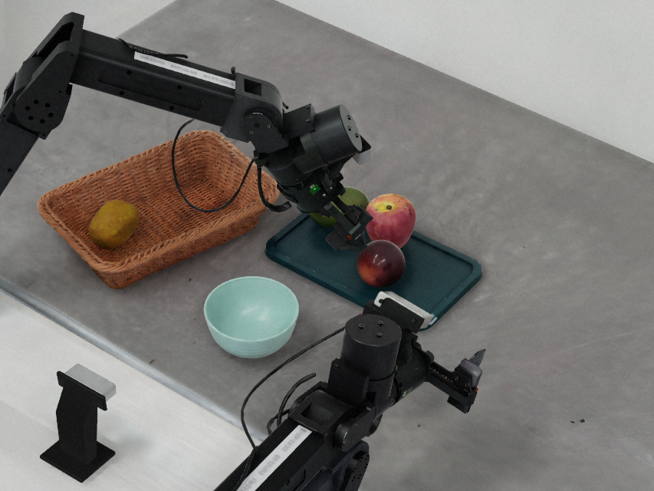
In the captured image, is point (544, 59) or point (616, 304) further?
point (544, 59)

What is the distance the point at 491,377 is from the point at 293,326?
0.845 ft

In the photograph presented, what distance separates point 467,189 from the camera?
2.280m

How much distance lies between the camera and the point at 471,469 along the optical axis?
1875 mm

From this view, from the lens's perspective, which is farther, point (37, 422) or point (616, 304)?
point (616, 304)

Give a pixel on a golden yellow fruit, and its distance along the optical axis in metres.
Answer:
[103,232], 2.118 metres

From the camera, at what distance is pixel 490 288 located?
2.119 metres

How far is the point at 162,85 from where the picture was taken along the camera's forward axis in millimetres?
1813

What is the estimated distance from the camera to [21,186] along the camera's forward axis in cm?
227.0

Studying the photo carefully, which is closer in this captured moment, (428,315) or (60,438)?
(428,315)

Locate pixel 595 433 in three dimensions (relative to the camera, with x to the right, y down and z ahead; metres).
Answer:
(0.326, 0.228, 1.922)

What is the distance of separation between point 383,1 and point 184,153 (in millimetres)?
460

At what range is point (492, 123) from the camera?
94.67 inches

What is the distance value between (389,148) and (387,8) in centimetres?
28.0

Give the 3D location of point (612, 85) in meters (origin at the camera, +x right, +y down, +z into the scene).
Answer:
(0.418, -0.233, 2.307)

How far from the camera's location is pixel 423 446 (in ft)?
6.238

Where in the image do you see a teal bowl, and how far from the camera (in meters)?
(260, 307), 2.055 meters

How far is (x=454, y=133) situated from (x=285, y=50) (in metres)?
0.340

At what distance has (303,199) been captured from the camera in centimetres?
194.4

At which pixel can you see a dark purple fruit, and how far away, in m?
(389,271), 2.069 m
